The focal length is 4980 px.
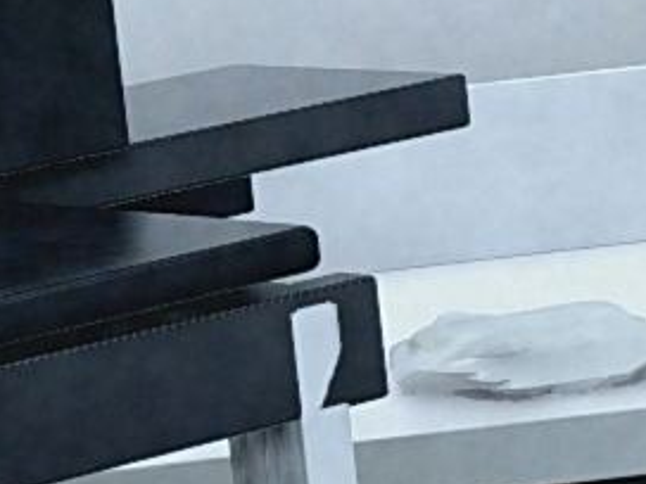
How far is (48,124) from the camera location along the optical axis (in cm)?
168.9

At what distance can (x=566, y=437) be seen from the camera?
2.37 m

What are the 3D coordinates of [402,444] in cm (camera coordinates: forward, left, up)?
(235.8, -3.8, -9.6)

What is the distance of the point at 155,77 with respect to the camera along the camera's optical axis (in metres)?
2.93

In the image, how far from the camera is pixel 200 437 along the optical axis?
1.54 meters

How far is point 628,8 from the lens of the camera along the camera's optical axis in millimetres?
2950

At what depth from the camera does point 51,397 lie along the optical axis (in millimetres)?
1500

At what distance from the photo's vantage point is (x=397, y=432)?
7.765 feet

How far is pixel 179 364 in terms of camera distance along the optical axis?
5.016ft

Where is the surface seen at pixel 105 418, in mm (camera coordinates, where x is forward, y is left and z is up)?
(1513, 66, -54)

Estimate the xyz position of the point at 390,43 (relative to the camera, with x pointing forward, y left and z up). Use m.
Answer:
(2.938, -0.040, 0.117)

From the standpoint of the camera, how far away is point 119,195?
172.2cm
